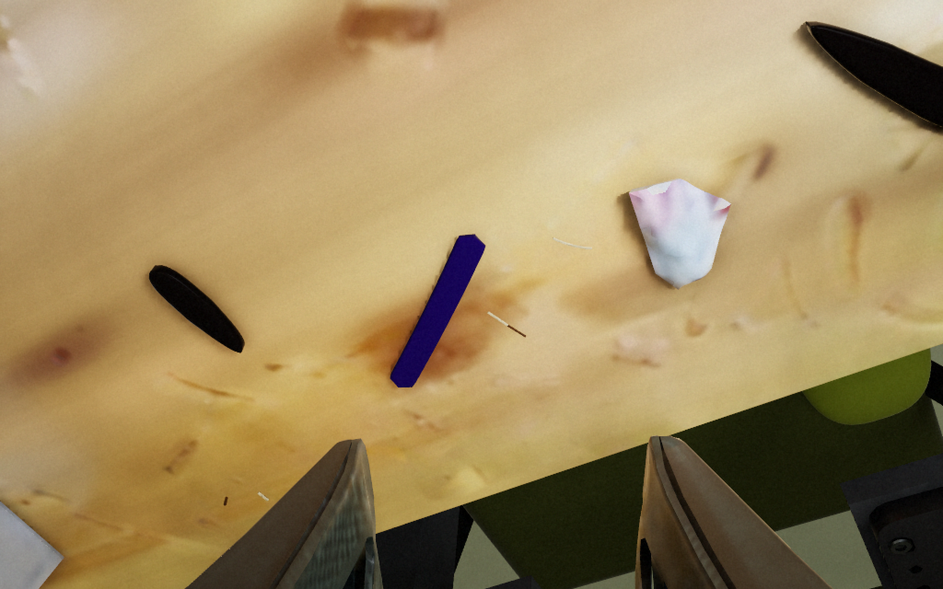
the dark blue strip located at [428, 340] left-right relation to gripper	left
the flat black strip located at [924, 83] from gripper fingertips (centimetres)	21.3
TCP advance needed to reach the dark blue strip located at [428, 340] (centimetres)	17.9
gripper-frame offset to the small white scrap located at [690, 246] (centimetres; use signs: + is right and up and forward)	[+6.7, -5.5, +16.7]
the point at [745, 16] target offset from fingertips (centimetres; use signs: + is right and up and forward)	[+7.4, +2.0, +17.6]
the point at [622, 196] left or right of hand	right
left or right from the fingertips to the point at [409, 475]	left
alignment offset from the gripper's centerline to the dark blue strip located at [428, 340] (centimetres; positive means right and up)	[-2.6, -10.4]
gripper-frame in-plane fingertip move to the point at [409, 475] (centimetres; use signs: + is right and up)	[-3.7, -18.4]
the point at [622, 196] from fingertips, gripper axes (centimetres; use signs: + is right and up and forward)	[+4.4, -4.2, +17.9]
